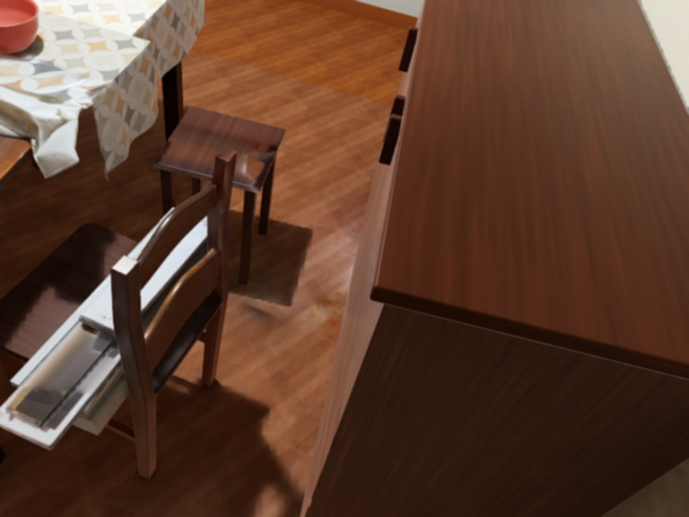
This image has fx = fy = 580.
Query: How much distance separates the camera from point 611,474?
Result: 33.5 inches
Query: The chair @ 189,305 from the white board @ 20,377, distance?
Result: 13.6 inches
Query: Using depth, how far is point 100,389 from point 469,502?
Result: 28.0 inches
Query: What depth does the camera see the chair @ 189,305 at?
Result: 49.4 inches
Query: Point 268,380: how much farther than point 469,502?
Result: 32.1 inches
